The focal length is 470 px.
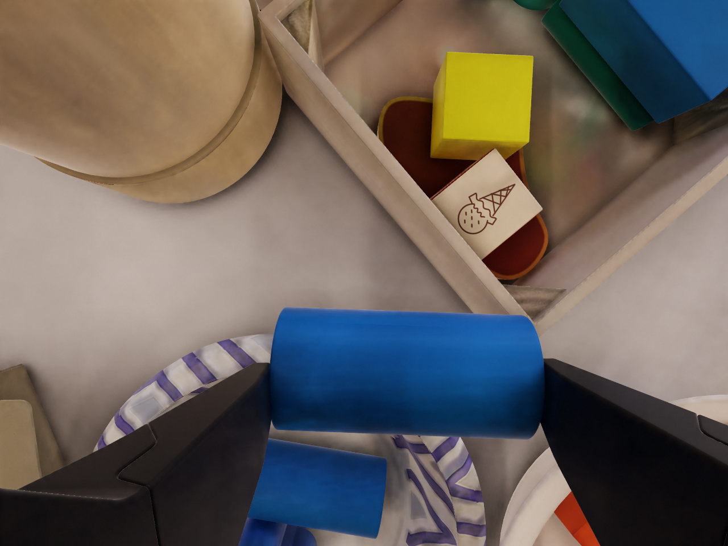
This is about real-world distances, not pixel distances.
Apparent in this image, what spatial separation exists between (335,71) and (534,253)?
0.113m

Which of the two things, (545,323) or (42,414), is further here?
(42,414)

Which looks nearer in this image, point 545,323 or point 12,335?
point 545,323

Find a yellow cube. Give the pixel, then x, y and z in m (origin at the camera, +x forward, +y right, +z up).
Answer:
(494,90), at (0.156, 0.044, 0.061)

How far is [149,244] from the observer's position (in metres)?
0.202

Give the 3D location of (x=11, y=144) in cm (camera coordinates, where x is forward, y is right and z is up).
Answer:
(11.5, -8.7, 3.2)

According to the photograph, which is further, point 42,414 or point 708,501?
point 42,414

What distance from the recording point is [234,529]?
0.079 meters

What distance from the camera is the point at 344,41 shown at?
0.625 feet

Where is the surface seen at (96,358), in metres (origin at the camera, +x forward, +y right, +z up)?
(0.202, -0.116, -0.037)

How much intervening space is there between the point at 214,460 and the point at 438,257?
12.1cm

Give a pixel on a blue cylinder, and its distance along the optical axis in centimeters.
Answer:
(329, 389), 9.9 centimeters

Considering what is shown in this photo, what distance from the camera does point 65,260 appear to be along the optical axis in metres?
0.201

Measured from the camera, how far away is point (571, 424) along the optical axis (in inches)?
3.47

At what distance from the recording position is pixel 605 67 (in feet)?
0.587

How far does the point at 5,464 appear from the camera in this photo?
0.149 meters

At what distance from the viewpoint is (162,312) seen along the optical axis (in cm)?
20.2

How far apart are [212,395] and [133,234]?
0.145m

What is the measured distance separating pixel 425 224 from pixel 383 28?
0.329 ft
